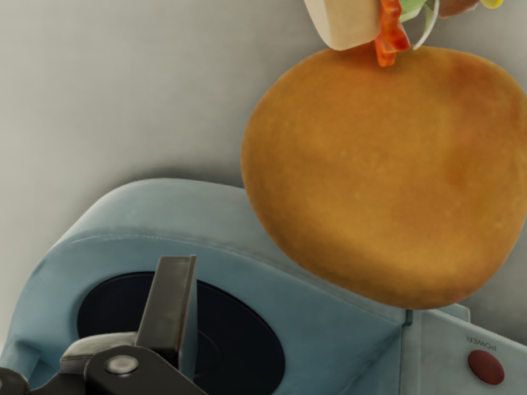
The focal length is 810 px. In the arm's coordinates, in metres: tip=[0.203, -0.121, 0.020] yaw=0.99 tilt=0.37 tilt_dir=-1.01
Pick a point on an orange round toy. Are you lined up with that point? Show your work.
Orange round toy: pixel (379, 225)
Where the gripper would land: (410, 168)
Gap right in the image ≈ -0.006 m
Gap up in the image ≈ -0.013 m
Image right, in the arm's axes = (cos(yaw), sin(yaw)) = (cos(0.99), sin(0.99)) = (0.549, 0.836)
Image up, in the arm's axes = (-sin(yaw), cos(yaw)) = (-0.836, 0.549)
Move = gap right × image right + gap up × image up = -0.006 × (0.549, 0.836) + (-0.013) × (-0.836, 0.549) = (0.008, -0.012) m
New position = tip + move = (0.203, -0.121) + (0.008, -0.012) = (0.211, -0.133) m
Distance to move = √(0.008² + (-0.012)²) = 0.014 m
Lined up (within 0.02 m)? 0.014 < 0.02, so yes
